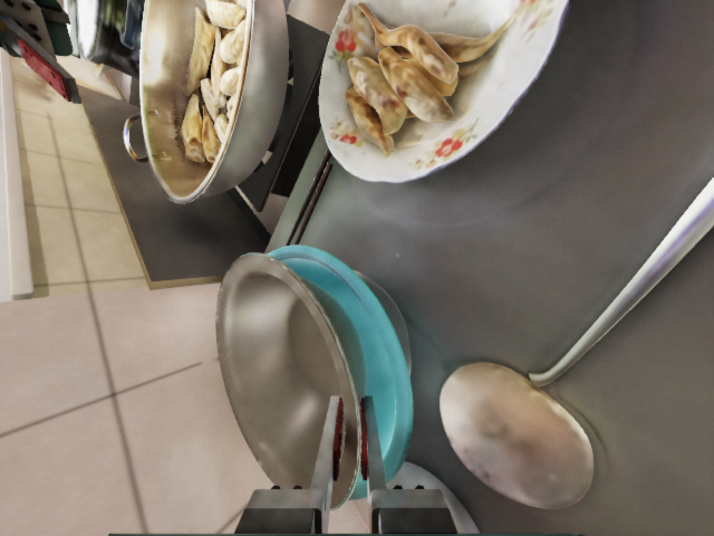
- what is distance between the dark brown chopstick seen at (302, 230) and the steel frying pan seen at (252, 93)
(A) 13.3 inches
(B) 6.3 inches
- B
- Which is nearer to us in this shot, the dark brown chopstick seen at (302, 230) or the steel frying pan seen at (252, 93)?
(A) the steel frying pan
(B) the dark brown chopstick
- A
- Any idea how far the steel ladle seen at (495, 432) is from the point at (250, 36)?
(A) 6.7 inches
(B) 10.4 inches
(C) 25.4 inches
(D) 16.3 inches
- D
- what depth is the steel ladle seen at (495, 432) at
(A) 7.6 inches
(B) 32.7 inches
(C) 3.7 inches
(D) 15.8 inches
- A
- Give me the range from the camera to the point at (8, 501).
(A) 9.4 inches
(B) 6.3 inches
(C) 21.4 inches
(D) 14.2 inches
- B
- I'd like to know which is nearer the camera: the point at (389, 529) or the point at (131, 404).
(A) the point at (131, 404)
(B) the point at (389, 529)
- B
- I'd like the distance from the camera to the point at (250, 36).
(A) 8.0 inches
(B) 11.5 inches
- A
